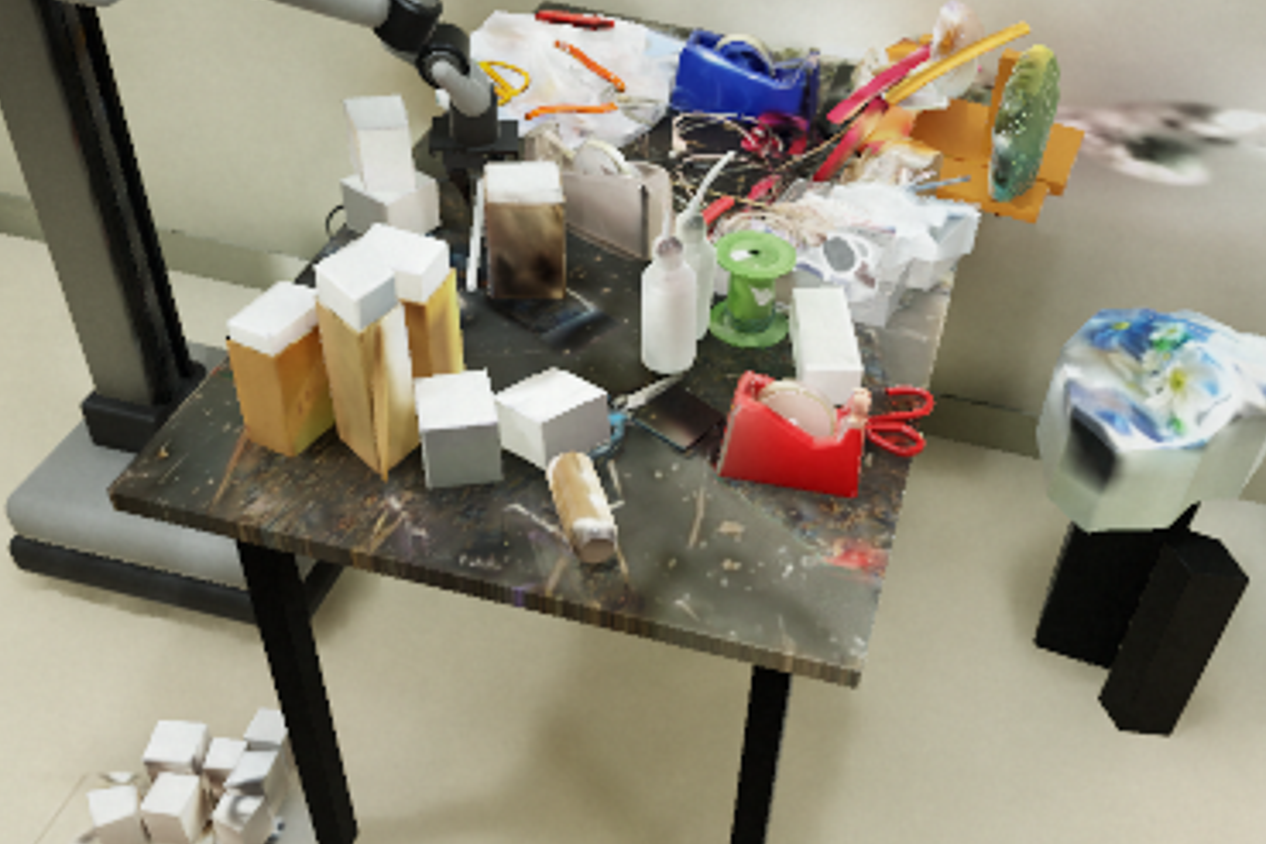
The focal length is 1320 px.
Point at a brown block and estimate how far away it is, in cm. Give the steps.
Location: (516, 211)
Edge pixels: (524, 165), (524, 297)
Size in pixels = 297 − 165 = 132 px
True size ≈ 15.3 cm
Depth = focal length × true size / size in pixels = 1320 × 15.3 / 132 = 153.0 cm
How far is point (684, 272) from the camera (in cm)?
141.5
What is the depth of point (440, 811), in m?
1.884
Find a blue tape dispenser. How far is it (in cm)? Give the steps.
Location: (753, 70)
Edge pixels: (679, 65), (819, 92)
Size in pixels = √((819 − 679)² + (92 − 65)²) = 143 px
True size ≈ 20.4 cm
Depth = focal length × true size / size in pixels = 1320 × 20.4 / 143 = 188.3 cm
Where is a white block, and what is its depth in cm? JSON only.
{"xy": [557, 420], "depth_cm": 130.9}
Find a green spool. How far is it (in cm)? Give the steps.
Location: (732, 320)
Edge pixels: (746, 346), (757, 230)
Size in pixels = √((757 − 746)² + (346 − 230)²) = 117 px
True size ≈ 13.4 cm
Depth = focal length × true size / size in pixels = 1320 × 13.4 / 117 = 151.2 cm
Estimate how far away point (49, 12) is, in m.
1.604
